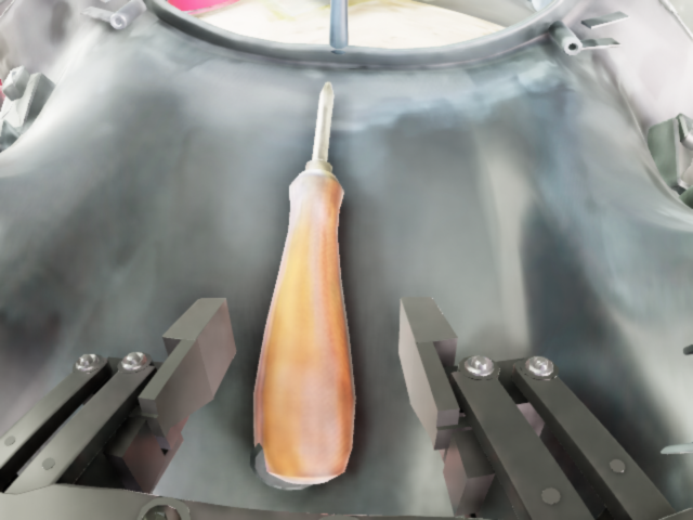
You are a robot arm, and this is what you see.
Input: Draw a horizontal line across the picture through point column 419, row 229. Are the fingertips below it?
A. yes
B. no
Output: A.
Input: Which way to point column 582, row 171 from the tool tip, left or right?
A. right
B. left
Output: A.
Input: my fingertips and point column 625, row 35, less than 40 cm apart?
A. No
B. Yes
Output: B.
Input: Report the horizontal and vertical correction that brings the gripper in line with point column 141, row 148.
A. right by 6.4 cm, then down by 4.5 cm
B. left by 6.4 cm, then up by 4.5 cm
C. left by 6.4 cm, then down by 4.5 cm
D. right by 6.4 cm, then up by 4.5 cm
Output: B.
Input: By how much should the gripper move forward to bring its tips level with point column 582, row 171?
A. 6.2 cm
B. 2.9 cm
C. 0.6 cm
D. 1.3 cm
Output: B.
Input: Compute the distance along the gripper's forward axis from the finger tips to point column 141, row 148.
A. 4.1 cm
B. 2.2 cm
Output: A.
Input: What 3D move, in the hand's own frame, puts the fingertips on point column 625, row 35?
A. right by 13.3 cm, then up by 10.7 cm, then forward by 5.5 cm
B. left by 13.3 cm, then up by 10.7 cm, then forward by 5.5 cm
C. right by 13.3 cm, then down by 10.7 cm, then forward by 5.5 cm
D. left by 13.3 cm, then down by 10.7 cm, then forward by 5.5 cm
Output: A.
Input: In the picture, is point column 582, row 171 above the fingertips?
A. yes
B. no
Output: A.
